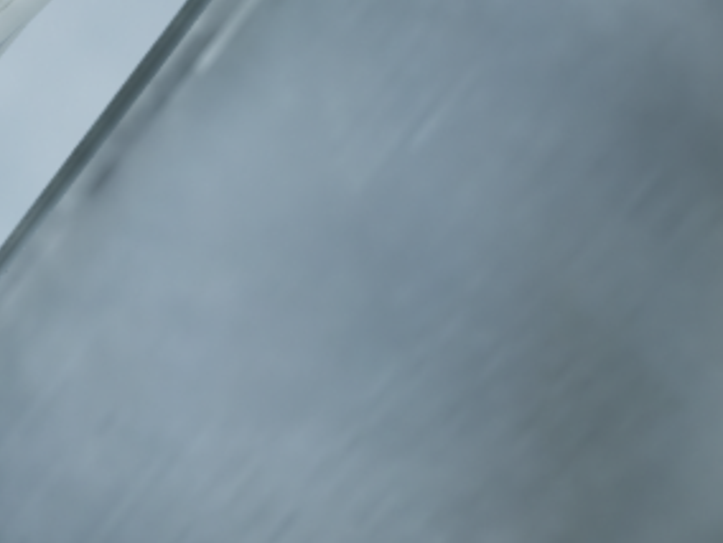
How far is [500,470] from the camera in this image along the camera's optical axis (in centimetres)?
17.3

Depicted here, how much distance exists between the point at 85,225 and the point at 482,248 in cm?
3.5

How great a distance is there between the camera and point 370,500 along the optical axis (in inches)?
6.83

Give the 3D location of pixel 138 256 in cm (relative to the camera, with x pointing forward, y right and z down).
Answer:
(16.9, -2.0, -0.1)

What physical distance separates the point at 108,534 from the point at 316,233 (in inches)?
1.36

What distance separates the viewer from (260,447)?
173 mm

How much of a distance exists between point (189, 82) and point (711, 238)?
0.157 feet

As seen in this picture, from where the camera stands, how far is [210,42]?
165 mm

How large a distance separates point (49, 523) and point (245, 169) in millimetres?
38

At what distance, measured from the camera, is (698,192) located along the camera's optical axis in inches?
6.59

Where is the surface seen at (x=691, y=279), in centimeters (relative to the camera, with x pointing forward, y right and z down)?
(16.9, 2.9, 0.1)

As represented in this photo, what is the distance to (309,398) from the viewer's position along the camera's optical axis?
6.75 inches

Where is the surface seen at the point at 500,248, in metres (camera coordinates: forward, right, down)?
(0.169, 0.012, -0.002)

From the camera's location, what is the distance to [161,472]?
173 mm

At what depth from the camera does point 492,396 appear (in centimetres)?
17.1

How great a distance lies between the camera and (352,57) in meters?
0.165

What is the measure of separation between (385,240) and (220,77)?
0.067 feet
